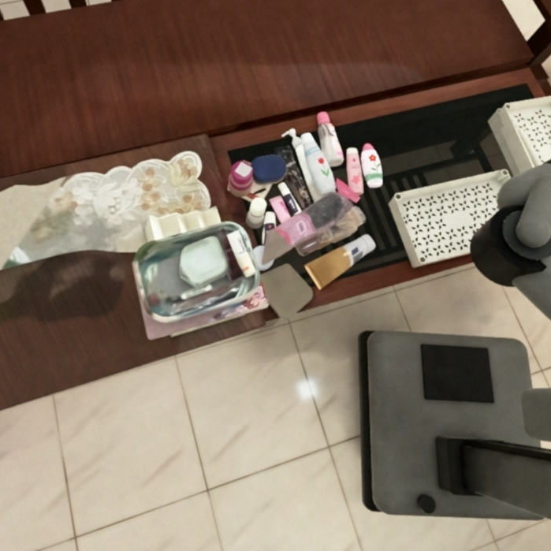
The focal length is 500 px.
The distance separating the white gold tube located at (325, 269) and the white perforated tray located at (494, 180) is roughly 0.54 meters.
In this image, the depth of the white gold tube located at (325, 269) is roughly 1.22 meters.
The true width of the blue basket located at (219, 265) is 0.16 meters.
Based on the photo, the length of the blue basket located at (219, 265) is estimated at 0.22 meters.
